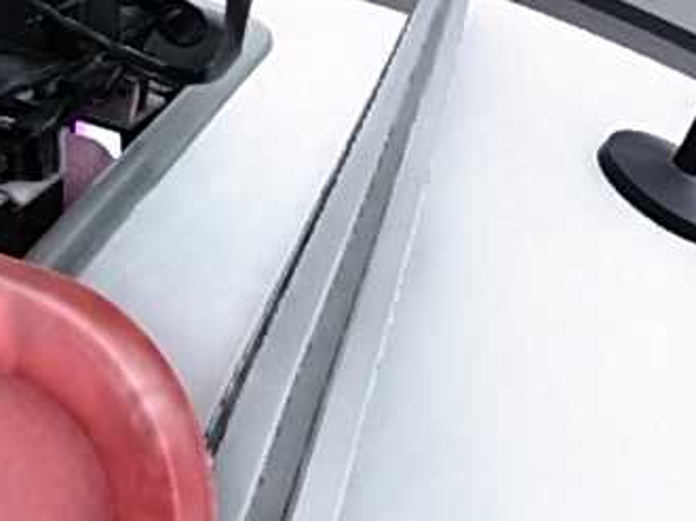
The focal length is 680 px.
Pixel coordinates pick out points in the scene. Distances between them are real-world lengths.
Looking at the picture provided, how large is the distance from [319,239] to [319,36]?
150 mm

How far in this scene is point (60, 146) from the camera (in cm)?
19.4

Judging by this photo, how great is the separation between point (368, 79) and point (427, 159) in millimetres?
68

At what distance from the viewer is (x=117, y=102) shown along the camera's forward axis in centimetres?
22.8

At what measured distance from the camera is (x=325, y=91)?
0.255m

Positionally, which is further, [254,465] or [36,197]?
[36,197]

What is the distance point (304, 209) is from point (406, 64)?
108 mm

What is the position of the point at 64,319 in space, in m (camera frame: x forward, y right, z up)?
(0.122, -0.055, -0.011)

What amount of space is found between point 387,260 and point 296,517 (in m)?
0.078

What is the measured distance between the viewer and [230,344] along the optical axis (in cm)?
15.5

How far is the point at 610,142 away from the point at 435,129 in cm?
12.3

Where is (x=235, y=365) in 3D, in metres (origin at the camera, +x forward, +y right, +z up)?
(0.151, -0.026, -0.024)

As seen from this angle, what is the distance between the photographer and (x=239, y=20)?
0.320 ft

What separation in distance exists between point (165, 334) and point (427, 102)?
14.5 cm

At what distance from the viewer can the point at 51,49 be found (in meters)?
0.188

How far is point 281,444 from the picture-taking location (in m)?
0.137

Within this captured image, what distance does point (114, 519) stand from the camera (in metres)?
0.110

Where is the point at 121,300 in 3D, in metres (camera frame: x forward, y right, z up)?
(0.157, -0.055, -0.009)

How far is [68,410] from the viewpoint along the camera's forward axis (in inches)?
4.86

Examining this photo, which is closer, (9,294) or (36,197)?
(9,294)

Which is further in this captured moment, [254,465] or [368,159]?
[368,159]
